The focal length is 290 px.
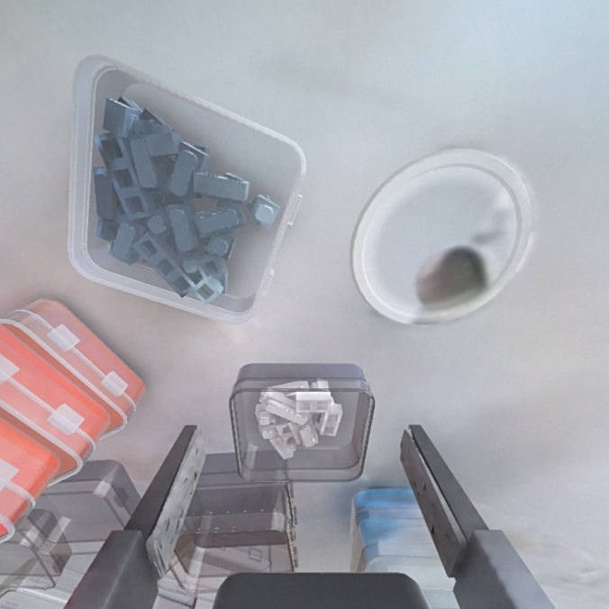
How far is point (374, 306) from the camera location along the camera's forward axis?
108 millimetres

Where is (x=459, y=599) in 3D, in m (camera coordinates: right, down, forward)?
(0.040, 0.077, 0.075)

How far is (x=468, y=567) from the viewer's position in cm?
7.1

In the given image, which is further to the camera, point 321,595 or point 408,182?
point 408,182

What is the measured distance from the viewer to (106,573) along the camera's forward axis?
0.059 m

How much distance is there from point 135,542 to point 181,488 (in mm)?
21

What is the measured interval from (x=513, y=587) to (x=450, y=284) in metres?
0.081

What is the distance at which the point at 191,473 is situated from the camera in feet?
0.303

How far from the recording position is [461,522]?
0.076 metres

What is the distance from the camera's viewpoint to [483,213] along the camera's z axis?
9.6cm

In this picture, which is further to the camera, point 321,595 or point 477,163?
point 477,163

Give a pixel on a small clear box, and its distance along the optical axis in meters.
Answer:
(306,445), 0.117 meters

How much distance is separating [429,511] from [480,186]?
10.1cm

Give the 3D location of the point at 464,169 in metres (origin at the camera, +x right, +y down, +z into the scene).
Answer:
(0.049, -0.041, 0.089)

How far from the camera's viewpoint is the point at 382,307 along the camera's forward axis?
109 mm

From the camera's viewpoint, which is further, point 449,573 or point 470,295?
point 470,295

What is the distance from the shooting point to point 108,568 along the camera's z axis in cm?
5.9

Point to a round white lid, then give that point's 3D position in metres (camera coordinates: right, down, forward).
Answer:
[459, 207], at (0.050, -0.032, 0.094)
